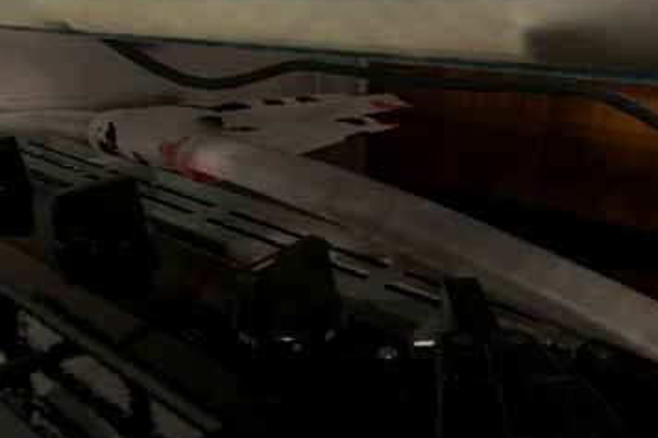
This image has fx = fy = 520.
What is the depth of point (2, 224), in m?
0.339
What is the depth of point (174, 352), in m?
0.206
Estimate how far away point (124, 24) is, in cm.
16.3
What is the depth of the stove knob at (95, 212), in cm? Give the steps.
Real span ≈ 4.9 cm
Edges: (87, 181), (108, 262)
Span in pixels = sqrt((108 - 87)^2 + (262 - 181)^2) = 84 px
Depth = focal length * real span / span in pixels = 520 * 4.9 / 84 = 30.3 cm
